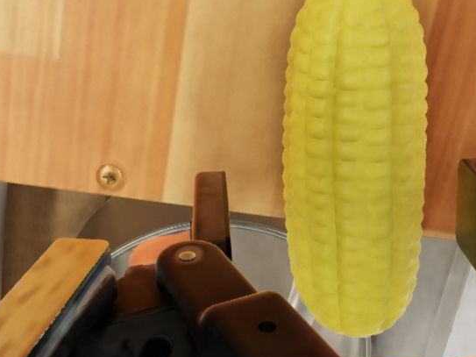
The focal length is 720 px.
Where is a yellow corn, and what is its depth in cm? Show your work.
Location: (373, 196)
Edges: (283, 152), (425, 157)
Apparent size = sqrt((425 - 283)^2 + (157 - 152)^2) = 142 px
Physical size ≈ 3.2 cm
Depth = focal length * physical size / apparent size = 720 * 3.2 / 142 = 16.2 cm
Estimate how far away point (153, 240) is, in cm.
13.8
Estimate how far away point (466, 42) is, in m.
0.178
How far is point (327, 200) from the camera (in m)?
0.161
